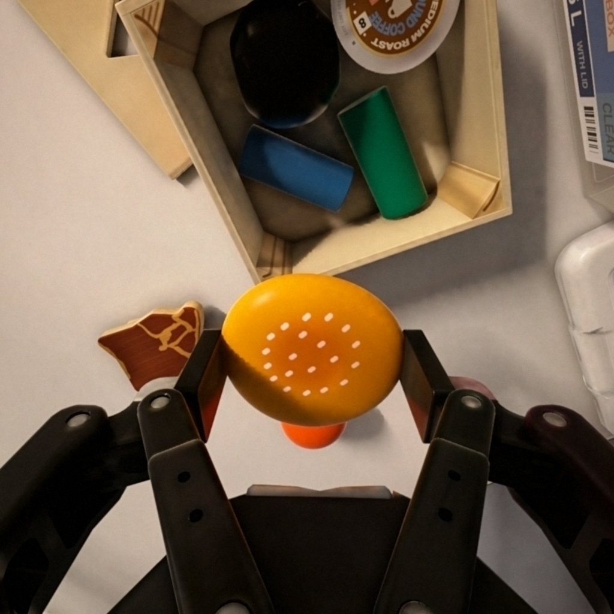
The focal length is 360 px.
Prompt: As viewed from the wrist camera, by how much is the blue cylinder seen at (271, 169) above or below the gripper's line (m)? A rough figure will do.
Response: 0.06 meters up

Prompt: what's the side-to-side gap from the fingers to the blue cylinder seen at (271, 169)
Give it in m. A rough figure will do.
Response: 0.02 meters left

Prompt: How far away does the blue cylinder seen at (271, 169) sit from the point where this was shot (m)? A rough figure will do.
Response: 0.19 meters

